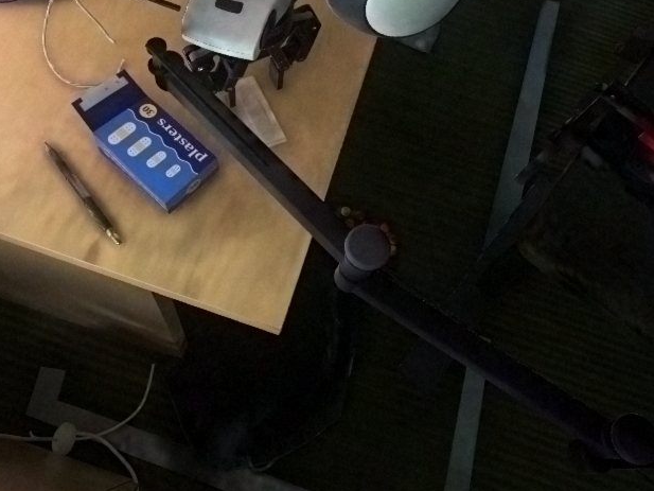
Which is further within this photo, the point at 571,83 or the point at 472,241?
the point at 571,83

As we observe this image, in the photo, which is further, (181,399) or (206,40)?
(181,399)

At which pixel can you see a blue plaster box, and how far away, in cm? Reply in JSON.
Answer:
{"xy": [166, 146], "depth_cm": 60.1}

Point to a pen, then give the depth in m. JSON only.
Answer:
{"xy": [90, 203], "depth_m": 0.604}

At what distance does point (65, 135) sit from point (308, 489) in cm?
92.5

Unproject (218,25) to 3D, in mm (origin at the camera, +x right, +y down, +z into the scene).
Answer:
(-84, -170, 456)

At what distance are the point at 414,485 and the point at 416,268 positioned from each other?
18.22 inches

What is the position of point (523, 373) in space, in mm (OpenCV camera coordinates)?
(148, 96, 481)

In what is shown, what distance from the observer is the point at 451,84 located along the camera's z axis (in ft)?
5.417

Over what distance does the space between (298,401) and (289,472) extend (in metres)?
0.165

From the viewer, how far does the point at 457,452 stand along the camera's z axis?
135.4cm

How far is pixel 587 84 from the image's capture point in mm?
1719

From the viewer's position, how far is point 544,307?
148.9 centimetres

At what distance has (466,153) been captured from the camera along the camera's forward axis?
1590mm

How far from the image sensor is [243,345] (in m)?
1.201

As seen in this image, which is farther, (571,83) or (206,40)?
(571,83)

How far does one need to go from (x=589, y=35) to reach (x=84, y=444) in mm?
1699

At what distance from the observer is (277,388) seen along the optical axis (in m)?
1.196

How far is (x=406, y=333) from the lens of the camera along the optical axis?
1417 millimetres
